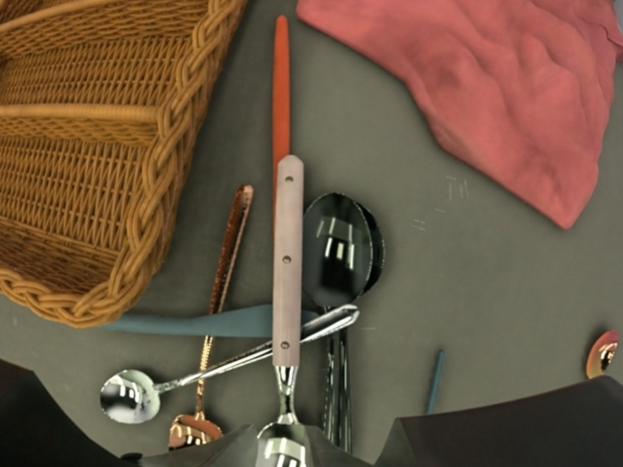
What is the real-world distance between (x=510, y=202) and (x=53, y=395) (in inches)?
13.56

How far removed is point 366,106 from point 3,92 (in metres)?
0.33

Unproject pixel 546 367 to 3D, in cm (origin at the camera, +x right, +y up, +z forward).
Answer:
(16.3, -9.2, 16.9)

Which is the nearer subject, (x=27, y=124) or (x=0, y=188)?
(x=27, y=124)

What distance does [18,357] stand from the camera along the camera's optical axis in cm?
16.2

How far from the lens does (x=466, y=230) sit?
0.590 ft

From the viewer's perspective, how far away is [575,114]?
0.15 m

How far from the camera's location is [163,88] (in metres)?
0.18

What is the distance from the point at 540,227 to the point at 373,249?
0.403 feet

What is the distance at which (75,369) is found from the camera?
164mm

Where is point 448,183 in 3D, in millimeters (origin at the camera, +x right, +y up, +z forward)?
(83, 30, 183)

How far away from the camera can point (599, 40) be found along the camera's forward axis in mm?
181

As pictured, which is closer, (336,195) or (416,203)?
(336,195)

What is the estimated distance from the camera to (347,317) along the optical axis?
0.15 m

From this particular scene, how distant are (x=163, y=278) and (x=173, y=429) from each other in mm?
92

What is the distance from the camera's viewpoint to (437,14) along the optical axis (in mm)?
167
